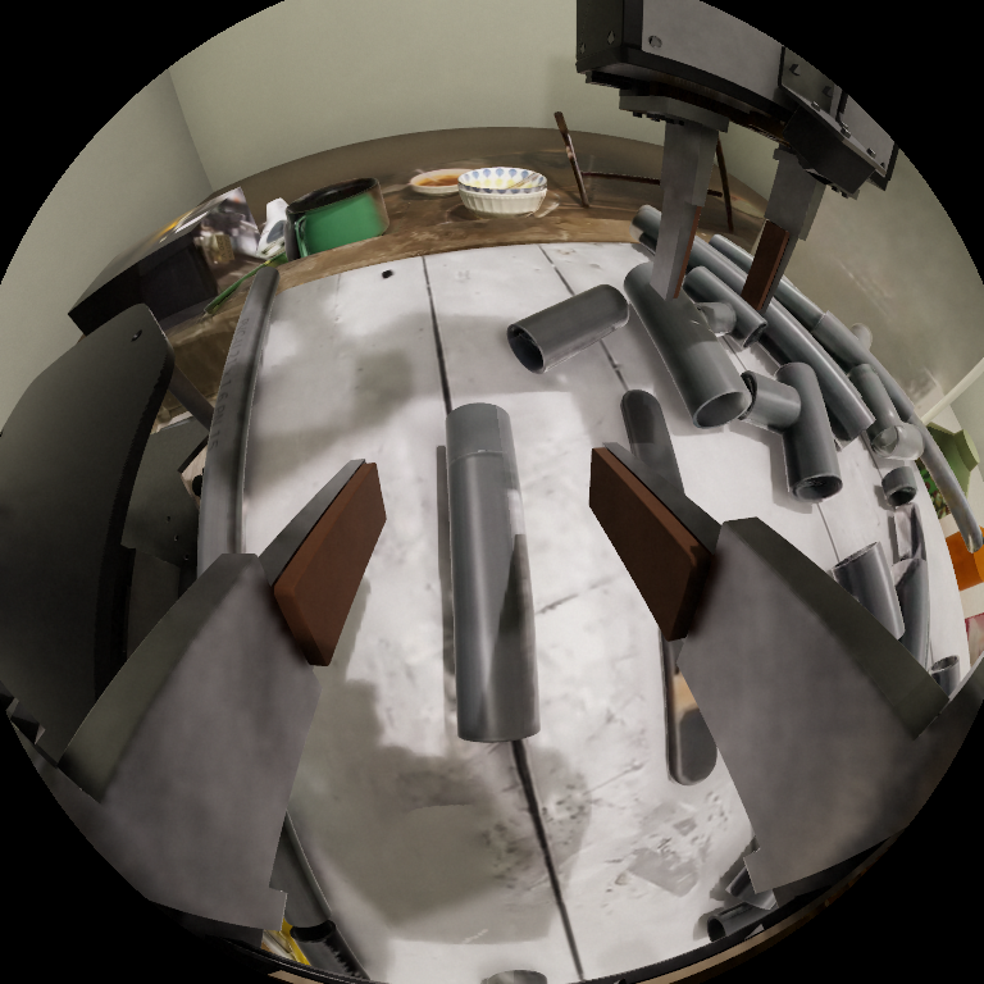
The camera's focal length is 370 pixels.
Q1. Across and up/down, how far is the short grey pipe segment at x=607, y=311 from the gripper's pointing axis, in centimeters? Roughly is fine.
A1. 7 centimeters right, 5 centimeters up.

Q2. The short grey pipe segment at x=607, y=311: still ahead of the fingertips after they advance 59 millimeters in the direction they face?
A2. Yes.

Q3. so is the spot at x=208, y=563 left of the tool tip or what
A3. Yes.

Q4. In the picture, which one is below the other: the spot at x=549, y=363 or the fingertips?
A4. The fingertips.

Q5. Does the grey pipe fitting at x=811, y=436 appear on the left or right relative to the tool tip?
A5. Right.

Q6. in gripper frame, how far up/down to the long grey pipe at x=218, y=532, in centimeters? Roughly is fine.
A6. 3 centimeters down.

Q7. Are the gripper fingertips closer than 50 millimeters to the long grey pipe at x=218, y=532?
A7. No.

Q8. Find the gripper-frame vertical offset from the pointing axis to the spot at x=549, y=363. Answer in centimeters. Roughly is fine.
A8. 2 centimeters up.

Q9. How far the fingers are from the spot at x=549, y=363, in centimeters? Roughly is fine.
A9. 10 centimeters.

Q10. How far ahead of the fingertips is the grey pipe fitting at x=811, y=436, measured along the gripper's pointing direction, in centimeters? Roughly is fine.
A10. 5 centimeters.

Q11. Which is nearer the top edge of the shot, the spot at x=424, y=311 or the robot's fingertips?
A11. The spot at x=424, y=311.

